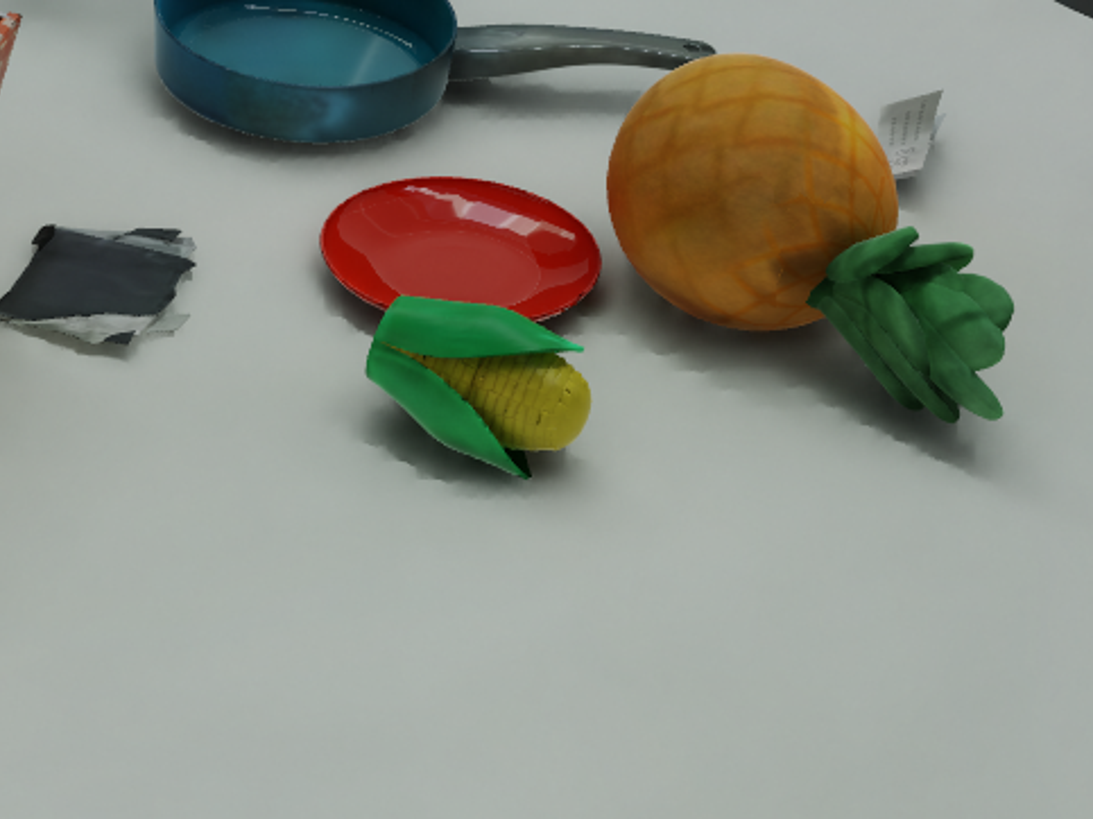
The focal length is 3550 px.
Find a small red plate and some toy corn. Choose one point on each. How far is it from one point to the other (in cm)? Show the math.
Small red plate: pixel (390, 243), depth ≈ 124.5 cm
Toy corn: pixel (431, 360), depth ≈ 113.4 cm
Gap across the image ≈ 5.8 cm
Depth gap = 124.5 − 113.4 = 11.1 cm
Straight-line distance = √(gap across the image² + depth gap²) = √(5.8² + 11.1²) = 12.5 cm
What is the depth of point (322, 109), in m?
1.283
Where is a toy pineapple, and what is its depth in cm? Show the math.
Location: (689, 177)
Edges: (606, 189), (970, 261)
Size in pixels = √((970 − 606)² + (261 − 189)²) = 371 px
Physical size ≈ 12.6 cm
Distance = focal length × physical size ÷ size in pixels = 3550 × 12.6 ÷ 371 = 120.6 cm
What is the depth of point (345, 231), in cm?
124.0
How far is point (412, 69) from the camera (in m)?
1.343
